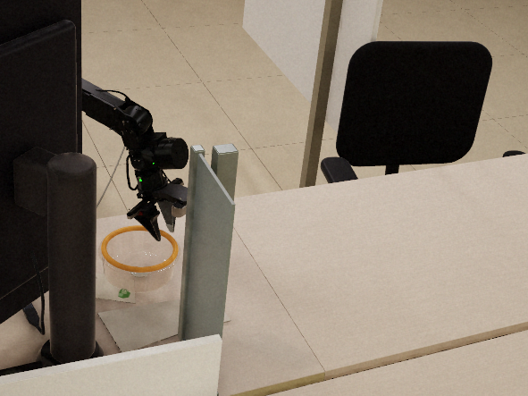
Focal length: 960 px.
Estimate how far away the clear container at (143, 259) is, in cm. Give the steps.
True span ≈ 15.7 cm
Edges: (100, 259), (179, 259)
Span in the image = 179 - 100 = 79 px
Depth = focal length · true span / span in the image = 960 · 15.7 / 79 = 190.8 cm
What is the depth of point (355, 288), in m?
2.032
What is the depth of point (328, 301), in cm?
198.3
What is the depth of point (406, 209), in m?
2.318
